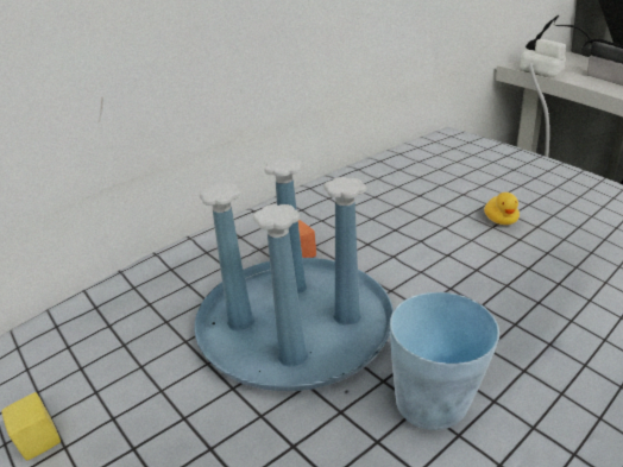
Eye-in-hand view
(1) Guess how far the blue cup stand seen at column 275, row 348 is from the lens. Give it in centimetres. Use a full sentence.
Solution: In this image, the depth of the blue cup stand seen at column 275, row 348 is roughly 43.1 centimetres.
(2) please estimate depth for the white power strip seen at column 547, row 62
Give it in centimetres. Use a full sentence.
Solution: The camera sees the white power strip seen at column 547, row 62 at a depth of 89.0 centimetres.
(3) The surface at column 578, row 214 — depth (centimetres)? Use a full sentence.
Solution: The distance between the lens and the surface at column 578, row 214 is 63.2 centimetres.
